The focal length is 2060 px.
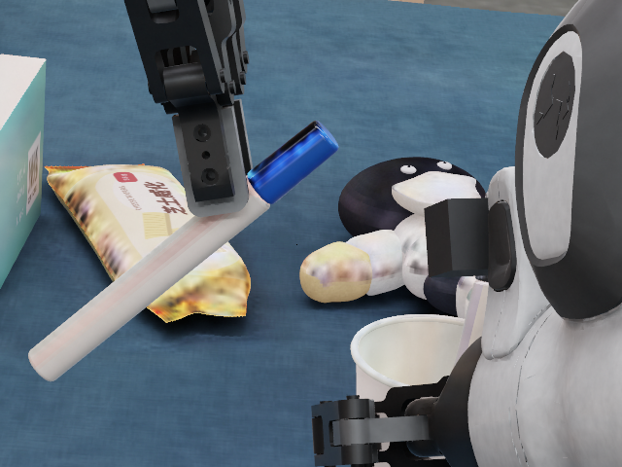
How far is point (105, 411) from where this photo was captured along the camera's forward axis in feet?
3.196

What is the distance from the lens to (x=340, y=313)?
1.095m

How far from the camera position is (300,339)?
106.3 centimetres

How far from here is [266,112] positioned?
136.9cm

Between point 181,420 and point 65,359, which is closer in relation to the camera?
point 65,359

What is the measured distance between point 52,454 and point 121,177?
10.43 inches

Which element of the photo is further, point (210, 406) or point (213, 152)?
point (210, 406)

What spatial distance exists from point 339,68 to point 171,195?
0.348 m

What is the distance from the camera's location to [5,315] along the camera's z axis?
1.057 meters

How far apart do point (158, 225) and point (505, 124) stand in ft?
1.190

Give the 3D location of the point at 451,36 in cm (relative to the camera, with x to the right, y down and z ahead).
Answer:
(10.6, -14.9, 155.8)

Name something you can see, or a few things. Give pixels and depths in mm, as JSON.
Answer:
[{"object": "white marker", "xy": [63, 341], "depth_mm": 764}]

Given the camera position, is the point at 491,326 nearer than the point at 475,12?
Yes

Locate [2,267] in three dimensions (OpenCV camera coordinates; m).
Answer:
(-0.162, 0.018, 1.082)

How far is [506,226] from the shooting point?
695 millimetres

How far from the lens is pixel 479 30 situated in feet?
5.176

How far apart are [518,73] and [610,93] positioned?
90.3cm

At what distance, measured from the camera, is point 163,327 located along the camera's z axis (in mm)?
1061
